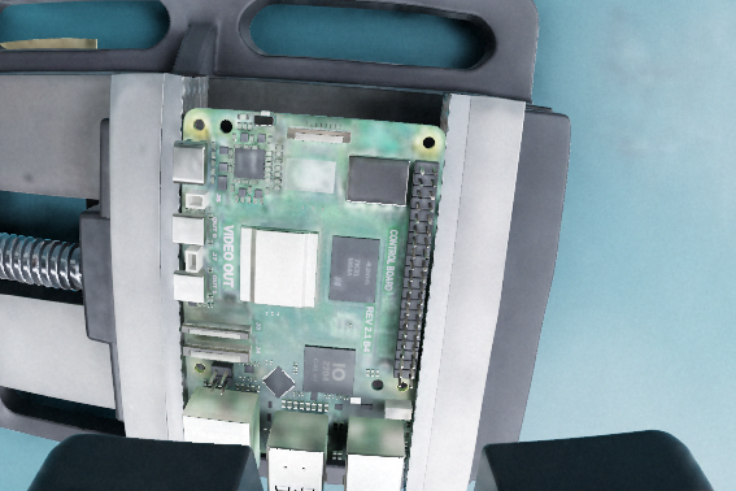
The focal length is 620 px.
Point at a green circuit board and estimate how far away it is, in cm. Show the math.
Location: (309, 250)
Edges: (174, 298), (425, 321)
Apparent span = sqrt((425 - 174)**2 + (321 - 298)**2) = 252 px
True span ~ 5.6 cm
Depth = focal length * true span / apparent span = 620 * 5.6 / 252 = 13.8 cm
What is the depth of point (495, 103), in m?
0.126
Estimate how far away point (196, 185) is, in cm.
12.9
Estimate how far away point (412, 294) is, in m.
0.134
